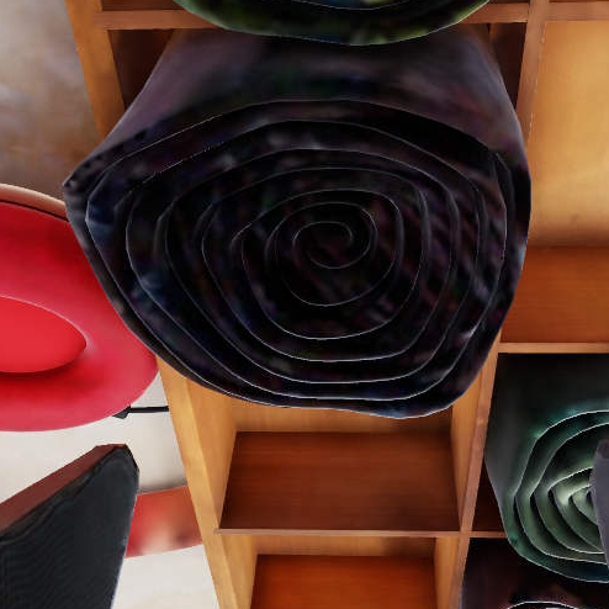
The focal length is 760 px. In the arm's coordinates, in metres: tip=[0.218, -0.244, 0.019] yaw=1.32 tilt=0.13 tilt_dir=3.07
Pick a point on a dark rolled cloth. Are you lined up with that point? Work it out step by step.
Dark rolled cloth: pixel (328, 154)
Spot straight below the gripper: (365, 329)
Gap right in the image ≈ -0.007 m
Gap up in the image ≈ 0.042 m
Image right, in the arm's axes = (cos(yaw), sin(yaw)) = (cos(1.32), sin(1.32)) = (0.248, 0.969)
Image up, in the arm's axes = (-sin(yaw), cos(yaw)) = (-0.969, 0.248)
Move = gap right × image right + gap up × image up = -0.007 × (0.248, 0.969) + 0.042 × (-0.969, 0.248) = (-0.042, 0.004) m
New position = tip + move = (0.218, -0.244) + (-0.042, 0.004) = (0.176, -0.240) m
Length of the move = √((-0.042)² + 0.004²) = 0.042 m
Lined up (within 0.02 m)? 0.042 ≥ 0.02, so no
